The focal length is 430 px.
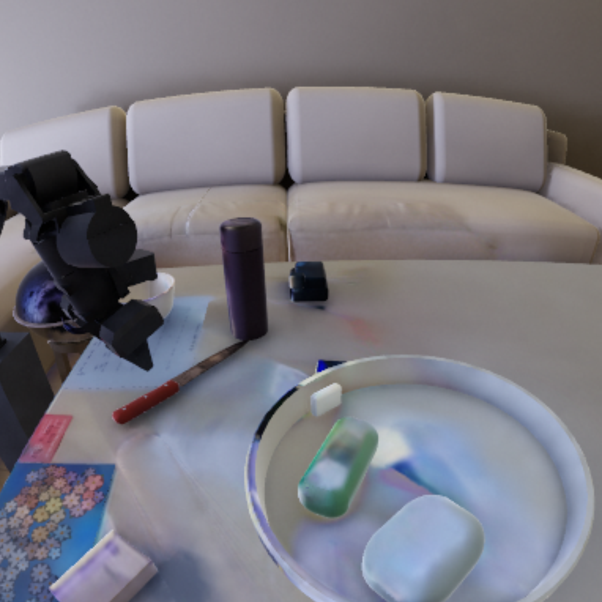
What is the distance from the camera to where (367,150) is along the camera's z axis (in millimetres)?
1936

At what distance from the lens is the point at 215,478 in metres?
0.43

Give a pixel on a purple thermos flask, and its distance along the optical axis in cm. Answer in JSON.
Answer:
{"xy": [248, 274], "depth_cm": 63.0}

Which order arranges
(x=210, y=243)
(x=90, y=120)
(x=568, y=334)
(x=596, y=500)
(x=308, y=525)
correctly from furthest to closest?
1. (x=90, y=120)
2. (x=210, y=243)
3. (x=568, y=334)
4. (x=596, y=500)
5. (x=308, y=525)

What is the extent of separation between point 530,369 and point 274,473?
44.7 cm

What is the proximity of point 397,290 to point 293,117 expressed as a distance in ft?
4.52

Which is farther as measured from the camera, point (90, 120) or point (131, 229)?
point (90, 120)

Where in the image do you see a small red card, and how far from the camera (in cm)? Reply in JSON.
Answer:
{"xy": [51, 435], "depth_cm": 47.9}

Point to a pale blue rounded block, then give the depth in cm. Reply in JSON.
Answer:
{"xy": [427, 542], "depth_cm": 23.8}

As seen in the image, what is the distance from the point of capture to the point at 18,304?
932 mm

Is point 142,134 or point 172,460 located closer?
point 172,460

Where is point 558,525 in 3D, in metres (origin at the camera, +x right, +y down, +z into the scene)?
(0.228, 0.191, 0.287)

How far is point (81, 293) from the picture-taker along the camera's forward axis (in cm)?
41.6

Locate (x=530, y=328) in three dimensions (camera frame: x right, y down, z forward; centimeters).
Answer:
(41.9, 4.4, 70.0)

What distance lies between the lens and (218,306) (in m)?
0.79

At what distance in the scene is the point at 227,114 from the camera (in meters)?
1.87

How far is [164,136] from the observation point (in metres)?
1.89

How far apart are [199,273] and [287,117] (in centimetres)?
130.6

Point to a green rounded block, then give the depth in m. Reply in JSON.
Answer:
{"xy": [342, 462], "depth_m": 0.321}

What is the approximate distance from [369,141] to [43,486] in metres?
1.92

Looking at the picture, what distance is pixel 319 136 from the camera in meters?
1.91

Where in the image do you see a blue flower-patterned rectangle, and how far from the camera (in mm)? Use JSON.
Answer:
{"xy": [40, 505], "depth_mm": 378}
